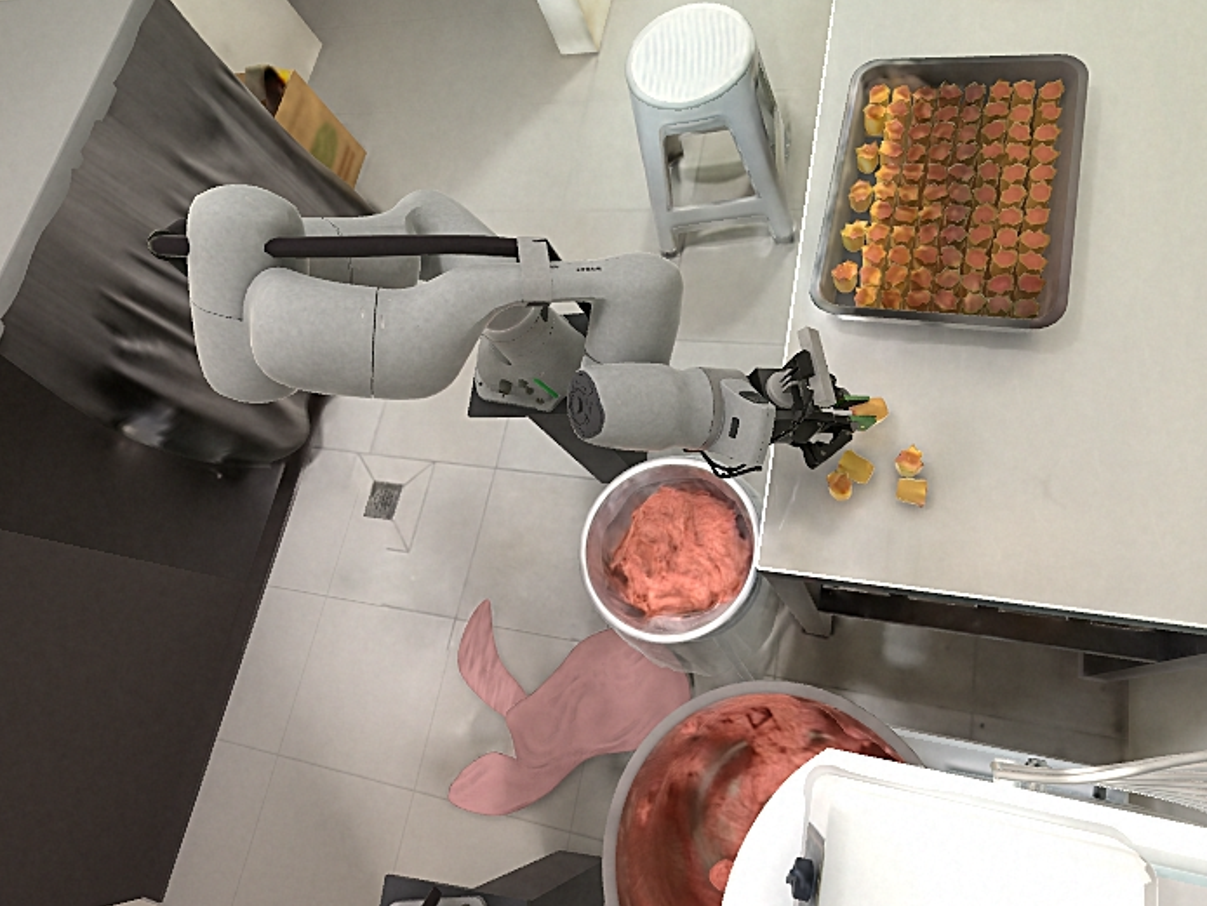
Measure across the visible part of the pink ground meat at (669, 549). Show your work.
True size ≈ 27.8 cm
Edge pixels: (610, 610), (731, 488)
Size in pixels = sqrt((731 - 610)^2 + (610 - 488)^2) = 172 px
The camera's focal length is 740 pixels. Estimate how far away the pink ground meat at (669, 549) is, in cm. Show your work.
Depth = focal length * true size / size in pixels = 740 * 27.8 / 172 = 119.6 cm
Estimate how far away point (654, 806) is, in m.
1.147
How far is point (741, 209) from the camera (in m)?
1.831
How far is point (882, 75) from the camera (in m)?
1.010
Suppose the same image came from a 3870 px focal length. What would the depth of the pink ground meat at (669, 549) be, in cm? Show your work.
Depth = focal length * true size / size in pixels = 3870 * 27.8 / 172 = 625.5 cm
